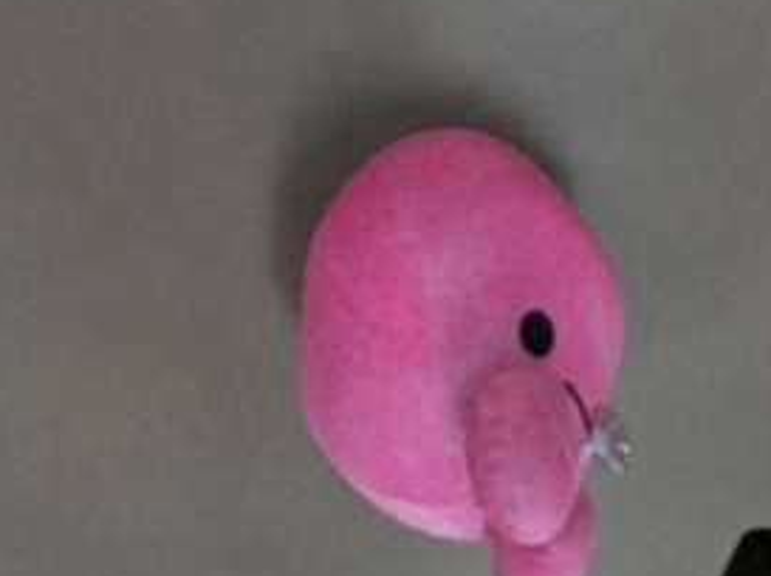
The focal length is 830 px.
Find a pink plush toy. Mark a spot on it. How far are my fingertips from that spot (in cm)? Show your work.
Where the fingertips would meet: at (310, 501), depth ≈ 9.1 cm
Pink plush toy: at (498, 306), depth ≈ 32.1 cm
Forward = object depth − fingertip depth = 32.1 − 9.1 = 23.0 cm
Right of the fingertips ≈ 6.1 cm
Down from the fingertips ≈ -2.6 cm
Straight-line distance = √(forward² + right² + down²) = √(23.0² + 6.1² + (-2.6)²) = 23.9 cm
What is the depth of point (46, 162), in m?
0.41
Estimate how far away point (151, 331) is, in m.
0.47
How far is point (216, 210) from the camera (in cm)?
42.7
